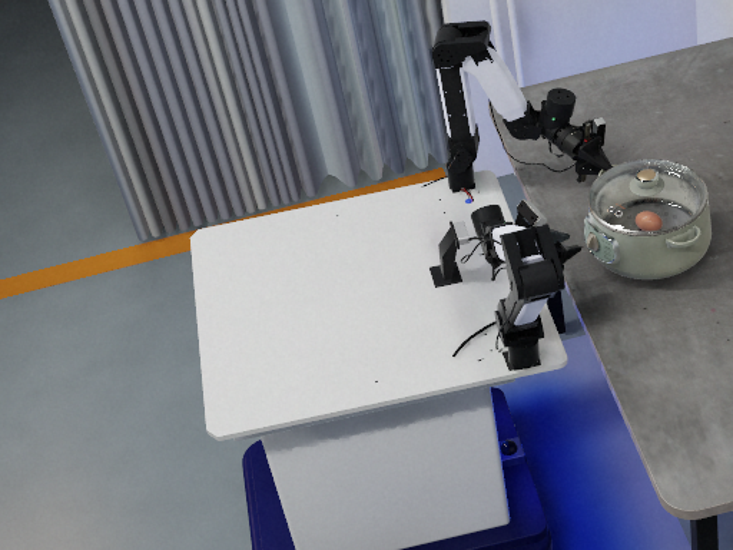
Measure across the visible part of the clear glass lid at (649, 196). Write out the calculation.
Physical span ≈ 23.5 cm
Edges: (588, 196), (706, 196)
Span in pixels = 706 - 588 = 118 px
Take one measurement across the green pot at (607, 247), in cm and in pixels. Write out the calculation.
Physical span ≈ 25.0 cm
Edges: (587, 247), (711, 235)
Span in pixels = √((711 - 587)² + (247 - 235)²) = 125 px
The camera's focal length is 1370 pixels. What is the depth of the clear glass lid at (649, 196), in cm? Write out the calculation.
Distance = focal length × physical span / span in pixels = 1370 × 23.5 / 118 = 272.8 cm
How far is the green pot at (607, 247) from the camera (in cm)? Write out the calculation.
Distance = focal length × physical span / span in pixels = 1370 × 25.0 / 125 = 274.0 cm
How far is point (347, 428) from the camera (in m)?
2.853
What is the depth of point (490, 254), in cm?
263.0
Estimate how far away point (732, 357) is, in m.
2.587
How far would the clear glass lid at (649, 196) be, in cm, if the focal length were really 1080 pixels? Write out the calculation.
Distance = focal length × physical span / span in pixels = 1080 × 23.5 / 118 = 215.1 cm
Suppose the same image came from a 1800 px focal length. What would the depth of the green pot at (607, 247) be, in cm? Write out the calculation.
Distance = focal length × physical span / span in pixels = 1800 × 25.0 / 125 = 360.0 cm
